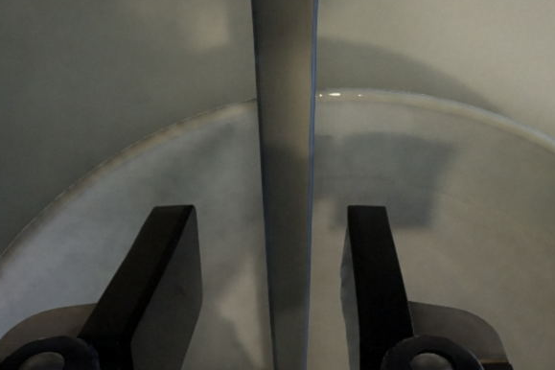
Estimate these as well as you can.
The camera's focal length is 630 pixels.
Operator: What lateral offset do the fingertips have to make up to be aligned with the surface at <517, 57> (inches)?
Robot: Roughly 2.6in right for the surface at <517, 57>.
Operator: Is the gripper going to be short of the silver utensil even after moving 2in in the direction it points? (yes/no)
Robot: no
Operator: distance from fingertips to the surface at <449, 191> (inches)?
Robot: That's about 2.4in.
Operator: From what the wrist cam shows, up or down to be dead-on the silver utensil?
Robot: Up, as the camera sees it.
